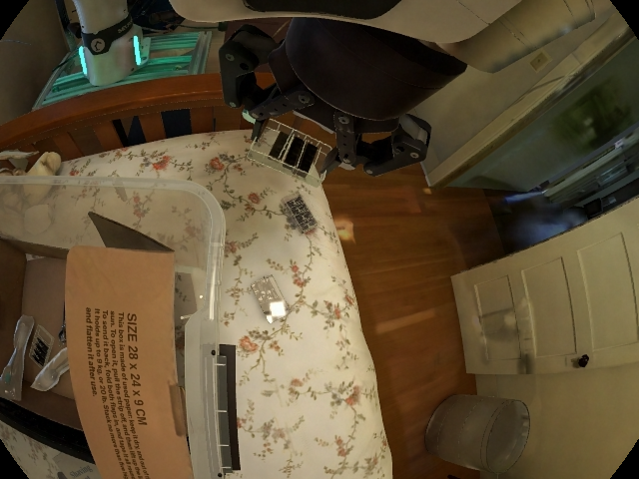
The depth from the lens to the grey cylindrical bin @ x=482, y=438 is 780mm.
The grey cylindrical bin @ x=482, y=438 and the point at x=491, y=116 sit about 1783mm from each other.
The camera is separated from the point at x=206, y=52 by 490mm.
